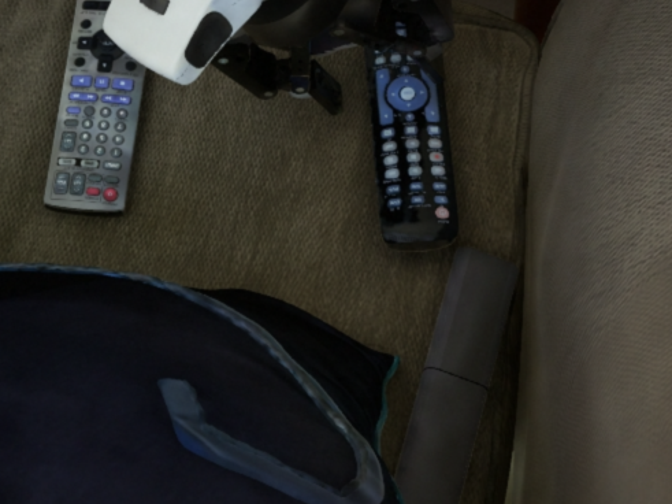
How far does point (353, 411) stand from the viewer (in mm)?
917

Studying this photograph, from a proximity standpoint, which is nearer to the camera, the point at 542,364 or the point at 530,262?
the point at 542,364

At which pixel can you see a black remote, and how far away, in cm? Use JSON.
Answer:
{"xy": [409, 204], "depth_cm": 110.4}

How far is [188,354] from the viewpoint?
2.800 feet

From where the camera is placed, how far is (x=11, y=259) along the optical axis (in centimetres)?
111.1

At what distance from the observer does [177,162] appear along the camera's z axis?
1143mm

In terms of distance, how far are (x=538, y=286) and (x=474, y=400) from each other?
7.9 cm

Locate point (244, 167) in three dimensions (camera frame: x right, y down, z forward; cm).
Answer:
(-5.7, -5.3, 114.4)

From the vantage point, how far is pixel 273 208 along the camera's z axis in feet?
3.721

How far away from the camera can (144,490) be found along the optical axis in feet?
2.448

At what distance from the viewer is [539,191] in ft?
3.631

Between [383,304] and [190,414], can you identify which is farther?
[383,304]

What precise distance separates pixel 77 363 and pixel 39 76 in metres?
0.401

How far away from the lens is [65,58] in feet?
3.860

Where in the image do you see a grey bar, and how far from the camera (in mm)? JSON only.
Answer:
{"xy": [429, 496], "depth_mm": 1036}

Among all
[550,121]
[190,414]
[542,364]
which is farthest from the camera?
[550,121]

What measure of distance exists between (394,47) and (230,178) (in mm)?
143

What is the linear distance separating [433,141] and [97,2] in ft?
0.781

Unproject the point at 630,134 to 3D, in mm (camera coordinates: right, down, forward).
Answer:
(153, -61, 952)
